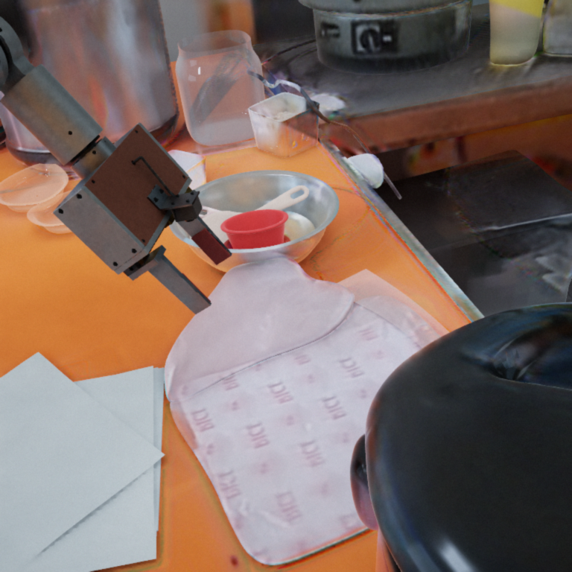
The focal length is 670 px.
**Question:** Estimate the camera's range to the translucent tub at (278, 124). Answer in a sentence.
**Answer:** It's 1207 millimeters away.

**Question:** So is the loose paper sheet at (121, 558) further from the camera than 900 millimeters, would you say?
**Answer:** No

**Question:** closest to cam between the big clear plastic jar at (219, 99) and the white paper sheets at (64, 478)? Tell me briefly.
**Answer:** the white paper sheets

**Question:** Hey, which is nearer the camera, the surface at (126, 101) or the surface at (129, 177)? Tell me briefly.
**Answer:** The surface at (129, 177), by the look of it.

**Question:** What's the camera depth reading for the surface at (562, 397)? Tell me briefly.
**Answer:** About 342 millimeters.

**Question:** Give me the direct distance from the loose paper sheet at (121, 558) to the big clear plastic jar at (219, 99). Tell me briefly.
**Answer:** Best guess: 908 millimeters.

